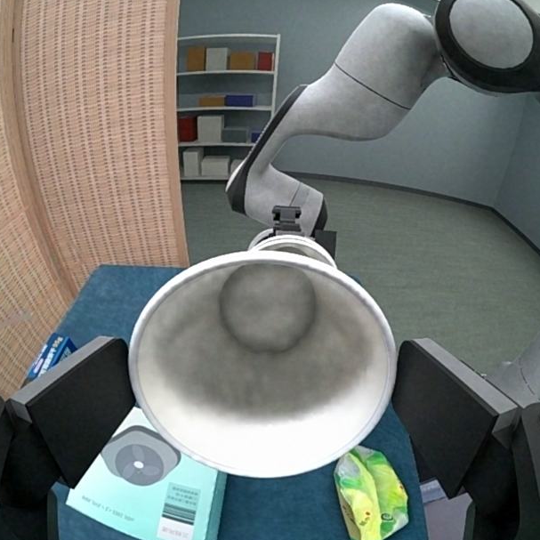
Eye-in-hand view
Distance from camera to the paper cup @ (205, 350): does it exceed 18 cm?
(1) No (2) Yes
(1)
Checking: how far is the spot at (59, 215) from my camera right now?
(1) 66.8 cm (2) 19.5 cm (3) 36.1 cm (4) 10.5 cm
(1)
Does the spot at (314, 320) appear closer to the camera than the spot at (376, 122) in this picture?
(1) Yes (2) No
(1)
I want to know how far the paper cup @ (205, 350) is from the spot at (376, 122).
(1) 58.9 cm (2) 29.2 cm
(2)
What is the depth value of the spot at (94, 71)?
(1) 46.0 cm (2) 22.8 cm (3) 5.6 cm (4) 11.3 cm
(1)
